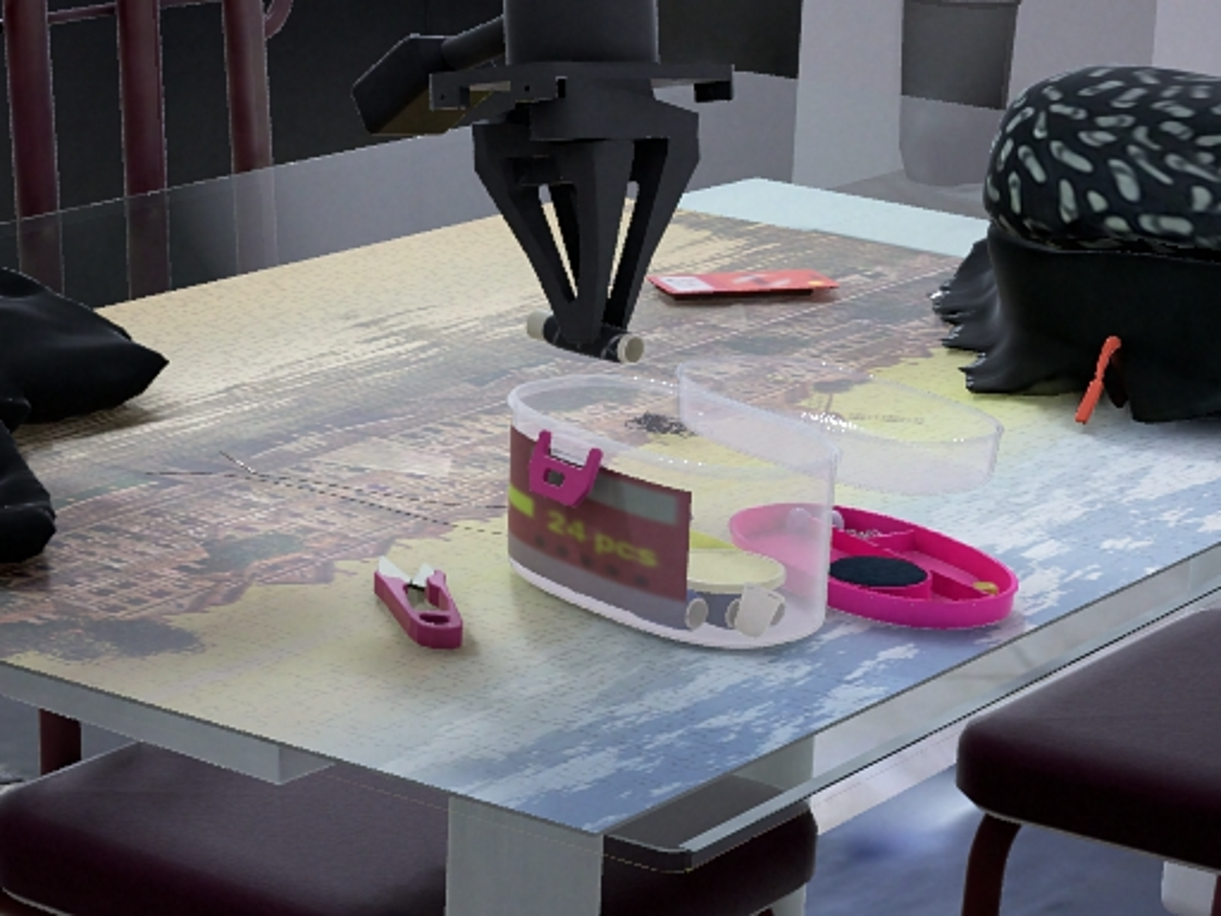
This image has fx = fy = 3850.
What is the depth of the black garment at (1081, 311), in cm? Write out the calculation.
Physical size ≈ 6.7 cm
Edges: (1067, 393), (1093, 250)
Size in pixels = √((1093 − 1067)² + (393 − 250)²) = 145 px
Distance = focal length × physical size ÷ size in pixels = 3850 × 6.7 ÷ 145 = 177.9 cm
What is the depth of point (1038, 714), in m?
2.306
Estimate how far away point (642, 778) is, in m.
1.254
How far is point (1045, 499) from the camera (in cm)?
160.5
